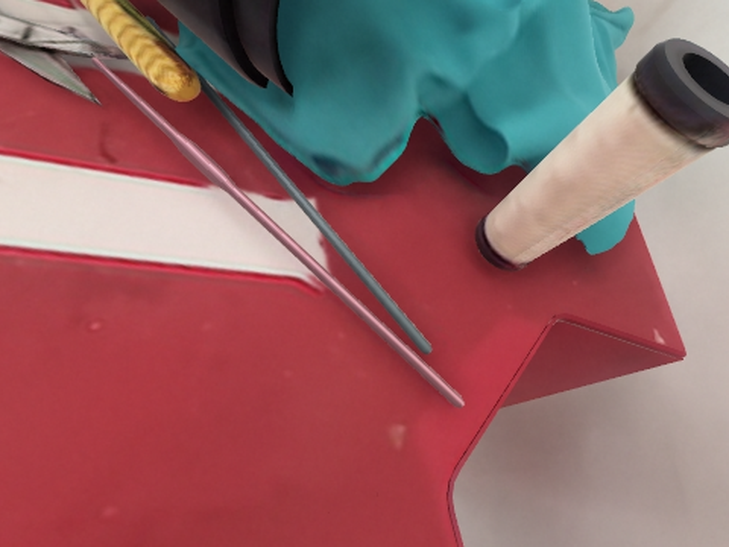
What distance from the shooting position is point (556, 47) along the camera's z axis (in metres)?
0.096

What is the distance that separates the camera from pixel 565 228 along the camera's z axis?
0.230 feet

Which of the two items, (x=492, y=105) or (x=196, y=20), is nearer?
(x=196, y=20)

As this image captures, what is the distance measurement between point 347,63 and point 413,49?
1.9 cm

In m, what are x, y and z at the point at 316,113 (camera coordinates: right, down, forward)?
(-0.011, -0.038, 0.076)

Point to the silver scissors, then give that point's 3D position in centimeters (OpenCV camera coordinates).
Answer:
(20, 44), at (-8.7, -5.8, 8.7)

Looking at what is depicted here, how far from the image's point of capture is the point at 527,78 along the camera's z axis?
9.4 centimetres

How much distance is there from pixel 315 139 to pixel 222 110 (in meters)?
0.033

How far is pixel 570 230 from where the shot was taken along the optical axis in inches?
2.78

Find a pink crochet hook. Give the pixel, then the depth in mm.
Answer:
(293, 246), 80 mm

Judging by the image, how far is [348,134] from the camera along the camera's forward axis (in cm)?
8.0

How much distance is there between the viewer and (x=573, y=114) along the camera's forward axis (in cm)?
9.4

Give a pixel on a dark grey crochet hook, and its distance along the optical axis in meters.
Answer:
[266,160], 0.089 meters

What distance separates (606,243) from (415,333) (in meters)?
0.072

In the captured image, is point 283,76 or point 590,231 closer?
point 283,76

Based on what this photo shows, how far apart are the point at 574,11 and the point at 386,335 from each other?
11.6 centimetres

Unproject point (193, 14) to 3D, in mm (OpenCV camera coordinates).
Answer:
(-35, -54, 68)

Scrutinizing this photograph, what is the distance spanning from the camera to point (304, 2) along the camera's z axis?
0.067 meters

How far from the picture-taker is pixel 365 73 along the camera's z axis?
7.7cm

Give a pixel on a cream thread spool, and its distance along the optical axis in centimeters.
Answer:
(679, 87), 4.3 centimeters
